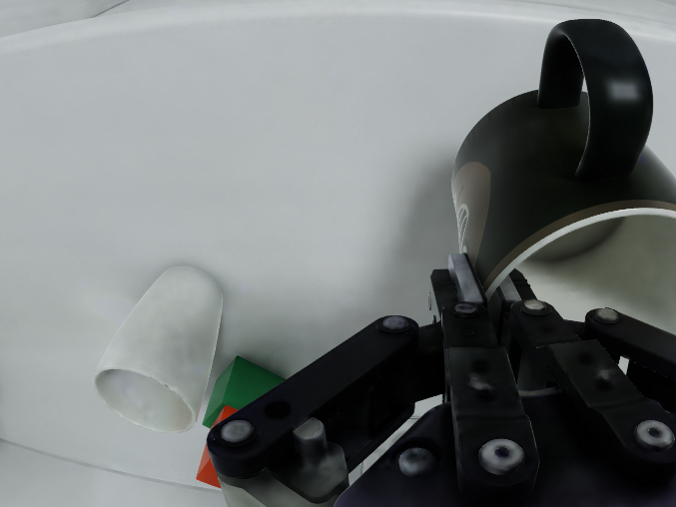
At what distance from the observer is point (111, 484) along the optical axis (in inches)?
24.57

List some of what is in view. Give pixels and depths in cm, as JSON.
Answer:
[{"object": "white cup", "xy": [163, 322], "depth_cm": 29.9}]

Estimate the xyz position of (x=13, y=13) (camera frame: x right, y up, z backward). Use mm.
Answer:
(-372, 263, -443)

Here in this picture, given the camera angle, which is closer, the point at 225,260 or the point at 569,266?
the point at 569,266

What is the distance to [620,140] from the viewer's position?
0.110 metres

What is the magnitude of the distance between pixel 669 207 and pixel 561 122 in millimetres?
56

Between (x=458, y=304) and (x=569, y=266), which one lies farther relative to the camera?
(x=569, y=266)

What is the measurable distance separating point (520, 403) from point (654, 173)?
9.4 cm

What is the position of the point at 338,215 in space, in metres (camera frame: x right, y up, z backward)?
(0.000, 0.024, -0.309)

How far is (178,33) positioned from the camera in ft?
0.806

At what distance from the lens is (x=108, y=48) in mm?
254

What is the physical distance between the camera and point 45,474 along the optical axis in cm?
63.0

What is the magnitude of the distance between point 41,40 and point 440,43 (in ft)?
0.777

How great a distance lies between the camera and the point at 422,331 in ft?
0.406

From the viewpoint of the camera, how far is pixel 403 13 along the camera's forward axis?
0.226 metres

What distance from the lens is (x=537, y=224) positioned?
0.419 ft

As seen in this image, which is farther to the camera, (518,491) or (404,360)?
(404,360)

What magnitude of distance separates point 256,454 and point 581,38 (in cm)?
12.2
